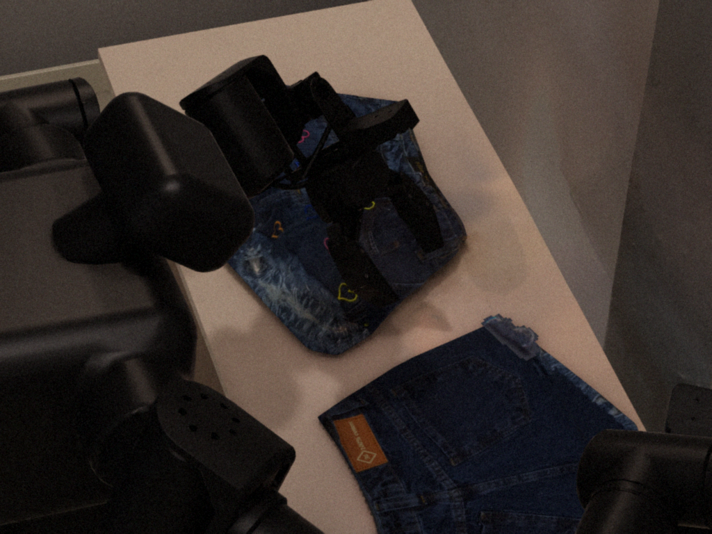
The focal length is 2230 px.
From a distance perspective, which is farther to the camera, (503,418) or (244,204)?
(503,418)

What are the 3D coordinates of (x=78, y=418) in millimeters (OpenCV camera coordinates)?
(-227, 124, 1825)

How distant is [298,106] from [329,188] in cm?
9.4

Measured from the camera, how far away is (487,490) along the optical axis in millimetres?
2364

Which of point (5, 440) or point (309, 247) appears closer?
point (5, 440)

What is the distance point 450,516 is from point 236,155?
44.0 cm

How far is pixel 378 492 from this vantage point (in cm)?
235.7

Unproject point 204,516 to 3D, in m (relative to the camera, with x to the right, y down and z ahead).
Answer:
(-0.120, 0.197, 1.759)

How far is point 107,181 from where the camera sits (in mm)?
1841

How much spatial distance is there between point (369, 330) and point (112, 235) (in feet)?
2.265

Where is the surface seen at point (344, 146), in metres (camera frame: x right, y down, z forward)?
(-0.012, -0.130, 2.407)

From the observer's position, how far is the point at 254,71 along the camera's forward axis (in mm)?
2377

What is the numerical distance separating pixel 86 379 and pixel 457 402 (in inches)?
28.12

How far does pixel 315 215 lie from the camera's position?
2.641 meters

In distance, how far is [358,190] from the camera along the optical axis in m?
2.412

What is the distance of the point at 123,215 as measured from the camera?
181.1 cm

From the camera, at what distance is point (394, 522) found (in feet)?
7.640

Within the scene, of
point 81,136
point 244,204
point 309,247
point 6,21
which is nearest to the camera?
point 244,204

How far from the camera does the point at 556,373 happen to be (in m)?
2.486

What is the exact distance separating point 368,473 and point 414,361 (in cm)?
17.3

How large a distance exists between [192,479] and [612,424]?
32.11 inches

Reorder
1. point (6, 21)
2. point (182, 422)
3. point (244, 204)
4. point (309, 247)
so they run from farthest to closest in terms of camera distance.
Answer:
point (6, 21)
point (309, 247)
point (244, 204)
point (182, 422)

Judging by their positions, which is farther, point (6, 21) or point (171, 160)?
point (6, 21)
